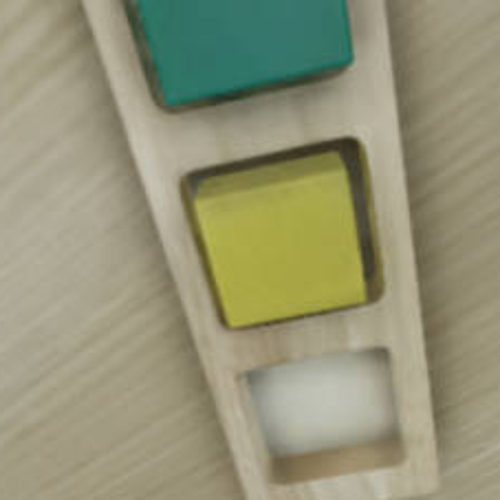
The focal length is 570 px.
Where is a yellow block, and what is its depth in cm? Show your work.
Location: (298, 232)
Edge pixels: (266, 165), (296, 314)
Span in the image = √((296 − 266)² + (314 − 165)²) = 152 px
Actual span ≈ 3.3 cm
Distance = focal length × actual span / span in the image = 570 × 3.3 / 152 = 12.4 cm
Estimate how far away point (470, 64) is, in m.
0.122
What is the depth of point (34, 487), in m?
0.175
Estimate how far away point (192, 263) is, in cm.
12.6
